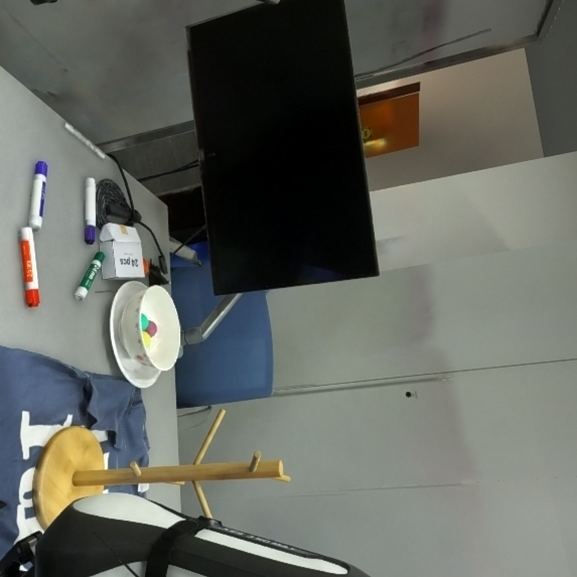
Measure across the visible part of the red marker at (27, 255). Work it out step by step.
Real size ≈ 9.5 cm
Edge pixels: (25, 227), (31, 288)
Size in the image = √((31 − 25)² + (288 − 227)²) = 61 px
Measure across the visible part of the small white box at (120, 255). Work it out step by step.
Real size ≈ 11.4 cm
Edge pixels: (117, 224), (123, 279)
Size in the image = √((123 − 117)² + (279 − 224)²) = 55 px
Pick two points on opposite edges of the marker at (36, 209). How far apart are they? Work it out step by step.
Real size ≈ 9.7 cm
Edge pixels: (34, 231), (40, 174)
Size in the image = √((40 − 34)² + (231 − 174)²) = 57 px
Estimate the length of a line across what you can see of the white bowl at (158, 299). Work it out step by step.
Real size ≈ 16.9 cm
Edge pixels: (150, 287), (150, 368)
Size in the image = 368 − 287 = 81 px
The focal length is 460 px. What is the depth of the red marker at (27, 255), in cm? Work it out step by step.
Distance from the camera = focal length × real size / size in the image = 460 × 9.5 / 61 = 71.6 cm
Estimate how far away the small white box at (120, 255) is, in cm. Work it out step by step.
Distance from the camera = focal length × real size / size in the image = 460 × 11.4 / 55 = 95.3 cm
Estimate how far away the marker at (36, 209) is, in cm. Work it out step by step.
Distance from the camera = focal length × real size / size in the image = 460 × 9.7 / 57 = 78.3 cm
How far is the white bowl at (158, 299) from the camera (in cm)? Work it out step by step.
Distance from the camera = focal length × real size / size in the image = 460 × 16.9 / 81 = 96.0 cm
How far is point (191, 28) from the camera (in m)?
1.095
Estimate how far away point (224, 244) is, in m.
1.048
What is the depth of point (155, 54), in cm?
148.0
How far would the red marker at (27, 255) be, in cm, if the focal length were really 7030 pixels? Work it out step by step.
Distance from the camera = focal length × real size / size in the image = 7030 × 9.5 / 61 = 1094.8 cm
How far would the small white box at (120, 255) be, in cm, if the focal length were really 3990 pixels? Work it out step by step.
Distance from the camera = focal length × real size / size in the image = 3990 × 11.4 / 55 = 827.0 cm
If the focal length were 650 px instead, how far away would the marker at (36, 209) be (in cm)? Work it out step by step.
Distance from the camera = focal length × real size / size in the image = 650 × 9.7 / 57 = 110.6 cm
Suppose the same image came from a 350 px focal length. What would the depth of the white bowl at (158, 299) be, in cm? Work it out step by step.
Distance from the camera = focal length × real size / size in the image = 350 × 16.9 / 81 = 73.0 cm
